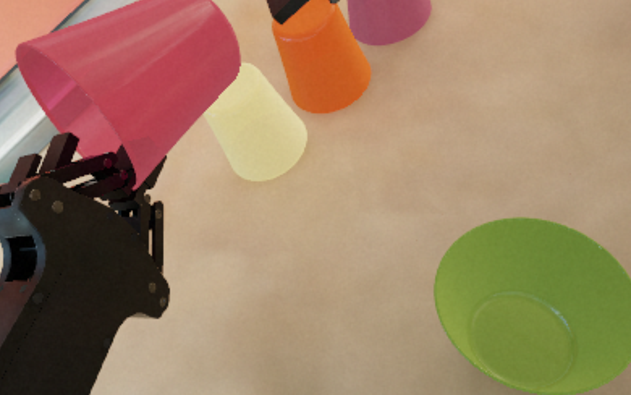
deeper of the yellow cup at (x=238, y=125) and the crimson cup at (x=177, y=57)	yellow cup
distance the green cup at (x=520, y=297) to the crimson cup at (x=177, y=57) (cm)	24
the green cup at (x=520, y=297)-the spot at pixel (x=105, y=169) closer to camera	spot at pixel (x=105, y=169)
closer: the spot at pixel (x=20, y=301) or the spot at pixel (x=89, y=208)	spot at pixel (x=20, y=301)
the spot at pixel (x=73, y=220) depth estimate (cm)	16
